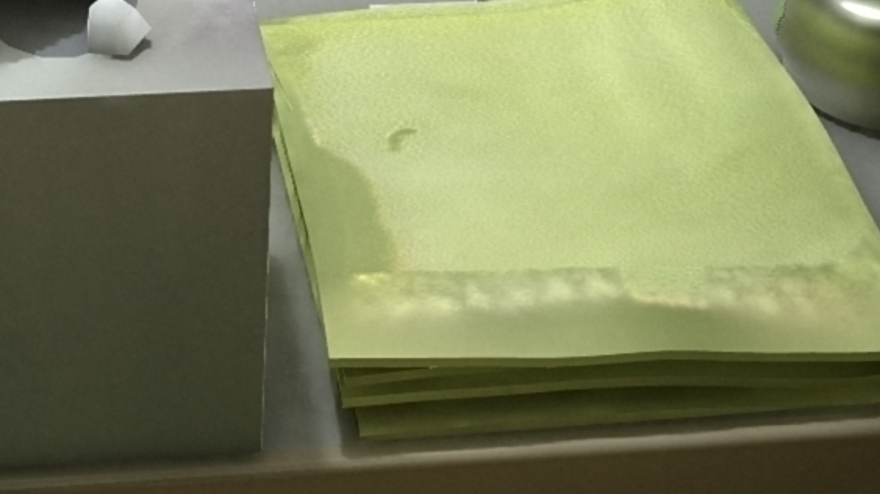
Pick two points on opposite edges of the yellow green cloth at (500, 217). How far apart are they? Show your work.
Physical size ≈ 17.8 cm
Opposite edges: (300, 243), (848, 172)
Size in pixels = √((848 - 300)² + (243 - 172)²) = 553 px
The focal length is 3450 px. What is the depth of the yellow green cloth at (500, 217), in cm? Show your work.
Distance from the camera = focal length × physical size / size in pixels = 3450 × 17.8 / 553 = 111.0 cm
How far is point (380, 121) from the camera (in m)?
1.099
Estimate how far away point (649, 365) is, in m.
1.022
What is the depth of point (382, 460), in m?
1.003
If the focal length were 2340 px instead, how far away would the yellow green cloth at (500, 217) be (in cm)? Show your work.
Distance from the camera = focal length × physical size / size in pixels = 2340 × 17.8 / 553 = 75.3 cm
